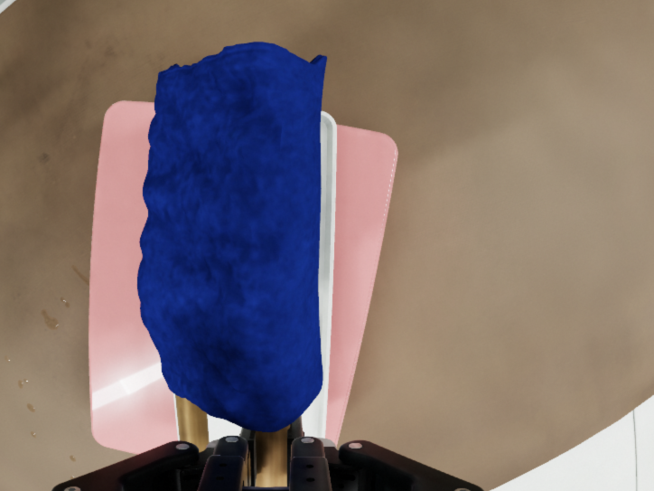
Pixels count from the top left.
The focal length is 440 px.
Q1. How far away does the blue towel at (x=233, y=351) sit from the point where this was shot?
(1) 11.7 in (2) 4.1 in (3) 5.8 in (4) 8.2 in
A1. 3

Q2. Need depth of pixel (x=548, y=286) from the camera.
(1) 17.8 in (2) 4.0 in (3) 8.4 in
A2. 1

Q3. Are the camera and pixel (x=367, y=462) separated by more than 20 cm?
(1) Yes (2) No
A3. 2

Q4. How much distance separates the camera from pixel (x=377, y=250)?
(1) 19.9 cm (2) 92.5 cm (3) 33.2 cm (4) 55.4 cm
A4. 3

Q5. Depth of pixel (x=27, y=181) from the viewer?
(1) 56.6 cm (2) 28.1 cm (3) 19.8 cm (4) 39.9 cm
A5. 4

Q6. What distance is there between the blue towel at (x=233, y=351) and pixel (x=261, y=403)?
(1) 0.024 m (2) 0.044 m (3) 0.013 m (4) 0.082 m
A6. 1

